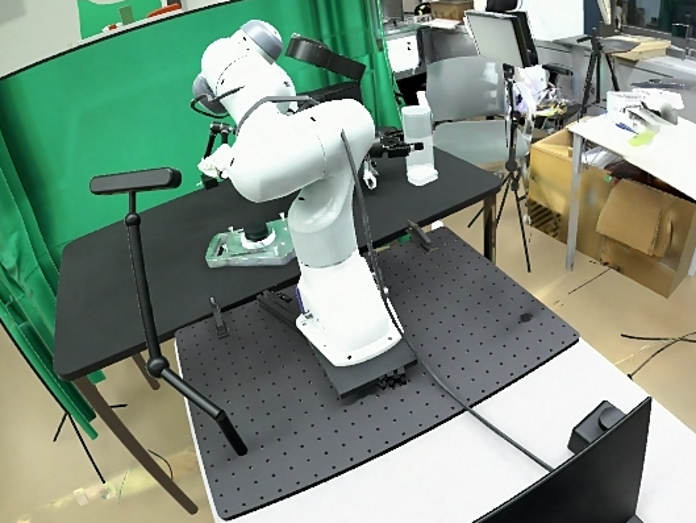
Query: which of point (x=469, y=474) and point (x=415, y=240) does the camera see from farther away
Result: Point (x=415, y=240)
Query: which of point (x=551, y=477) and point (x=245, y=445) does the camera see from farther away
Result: Point (x=245, y=445)
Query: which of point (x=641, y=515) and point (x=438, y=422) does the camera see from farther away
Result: Point (x=438, y=422)
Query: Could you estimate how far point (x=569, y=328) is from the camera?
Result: 80.3 cm
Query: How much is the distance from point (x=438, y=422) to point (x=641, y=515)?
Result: 34.5 cm
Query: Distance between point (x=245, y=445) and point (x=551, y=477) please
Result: 49.4 cm
